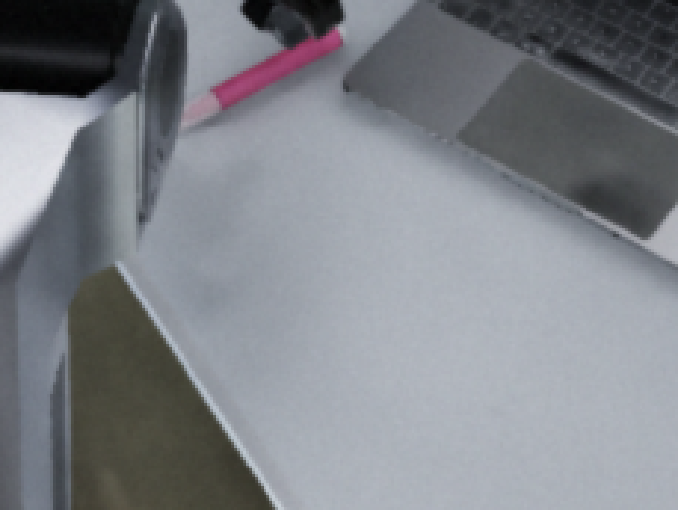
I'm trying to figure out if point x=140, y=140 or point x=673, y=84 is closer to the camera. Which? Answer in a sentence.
Point x=140, y=140 is nearer.
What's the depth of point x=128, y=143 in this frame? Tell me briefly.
Close to 523 millimetres.
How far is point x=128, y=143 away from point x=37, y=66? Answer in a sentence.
It comes to 38 millimetres.
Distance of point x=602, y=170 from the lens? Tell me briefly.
Approximately 953 millimetres.
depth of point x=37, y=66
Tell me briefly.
Depth: 527 millimetres.
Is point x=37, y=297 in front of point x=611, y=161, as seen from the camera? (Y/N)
Y
